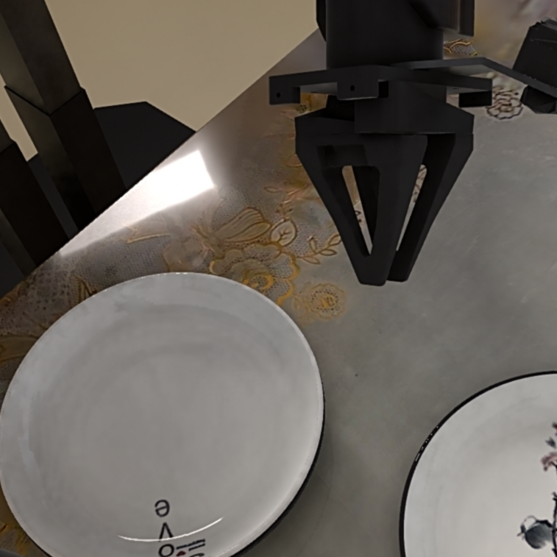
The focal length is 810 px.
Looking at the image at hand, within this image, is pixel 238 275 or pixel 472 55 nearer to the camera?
pixel 238 275

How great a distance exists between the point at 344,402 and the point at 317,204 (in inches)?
6.02

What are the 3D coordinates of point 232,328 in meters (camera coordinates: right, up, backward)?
(-0.028, -0.030, -0.491)

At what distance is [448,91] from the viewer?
0.409 metres

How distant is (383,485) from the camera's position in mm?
448

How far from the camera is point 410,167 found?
369mm

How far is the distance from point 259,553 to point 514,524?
0.135 metres

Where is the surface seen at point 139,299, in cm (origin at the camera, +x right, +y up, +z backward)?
(-8.5, -1.3, -49.9)

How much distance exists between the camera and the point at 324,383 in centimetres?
48.8

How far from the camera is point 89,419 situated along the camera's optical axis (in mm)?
473

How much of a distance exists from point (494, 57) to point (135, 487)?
420 millimetres

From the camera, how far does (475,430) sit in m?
0.439

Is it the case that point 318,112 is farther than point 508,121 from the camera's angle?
No

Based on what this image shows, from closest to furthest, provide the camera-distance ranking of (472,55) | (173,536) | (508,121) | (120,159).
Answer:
(173,536)
(508,121)
(472,55)
(120,159)

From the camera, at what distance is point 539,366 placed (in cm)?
47.8

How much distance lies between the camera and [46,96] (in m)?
0.832

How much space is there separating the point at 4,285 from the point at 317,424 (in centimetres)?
85.6
